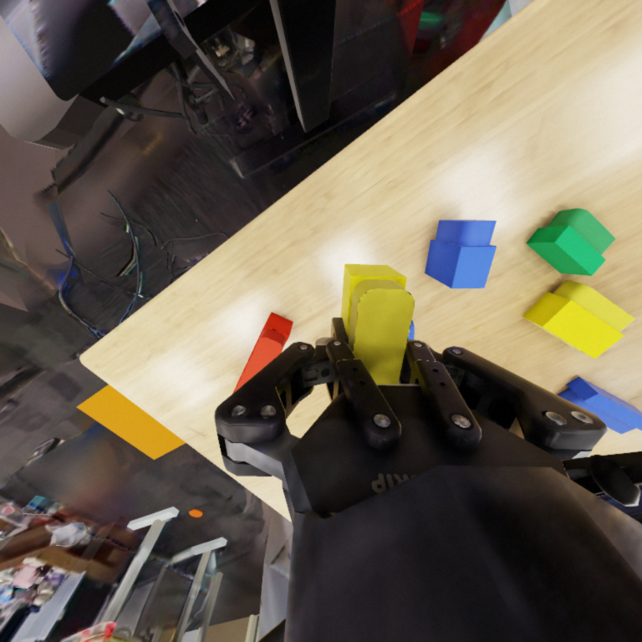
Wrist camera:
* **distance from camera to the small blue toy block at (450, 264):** 0.215 metres.
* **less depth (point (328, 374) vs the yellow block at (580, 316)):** Point (328, 374).
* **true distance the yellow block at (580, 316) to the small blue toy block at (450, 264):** 0.186 metres.
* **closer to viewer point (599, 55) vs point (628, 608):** Point (628, 608).
